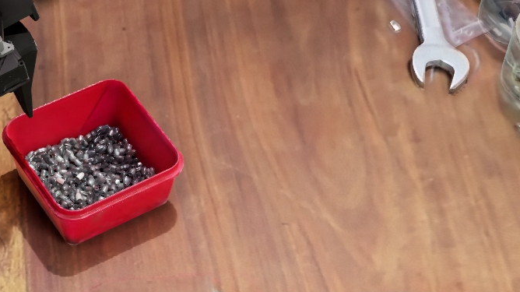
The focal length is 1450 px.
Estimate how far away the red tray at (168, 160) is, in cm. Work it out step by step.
True size ≈ 11.8 cm
Edges: (28, 188), (159, 127)
Size in the image = √((159 - 28)² + (188 - 127)²) = 145 px
Distance = focal length · true size / size in the image = 1450 · 11.8 / 145 = 118.0 cm
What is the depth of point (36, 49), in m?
1.08
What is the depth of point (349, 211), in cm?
122.0
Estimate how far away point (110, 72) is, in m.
1.30
